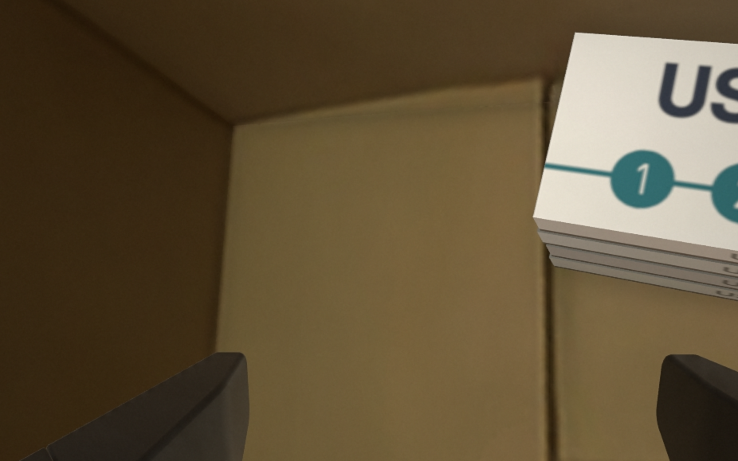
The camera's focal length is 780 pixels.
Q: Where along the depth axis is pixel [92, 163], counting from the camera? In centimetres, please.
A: 30.0
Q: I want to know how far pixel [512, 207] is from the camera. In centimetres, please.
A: 33.8
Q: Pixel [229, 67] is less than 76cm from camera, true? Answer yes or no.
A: yes
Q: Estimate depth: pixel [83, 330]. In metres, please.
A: 0.291
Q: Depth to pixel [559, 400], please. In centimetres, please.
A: 31.1
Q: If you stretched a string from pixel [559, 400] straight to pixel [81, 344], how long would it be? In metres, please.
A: 0.186
